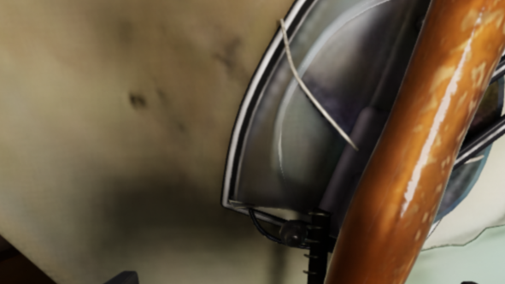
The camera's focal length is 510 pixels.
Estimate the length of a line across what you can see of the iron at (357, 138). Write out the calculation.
Real size ~ 12.5 cm
Opposite edges: (248, 83), (468, 194)
Apparent size = sqrt((468 - 248)**2 + (194 - 83)**2) = 246 px
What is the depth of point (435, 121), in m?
0.185
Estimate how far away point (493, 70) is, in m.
0.188
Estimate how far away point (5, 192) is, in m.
0.295
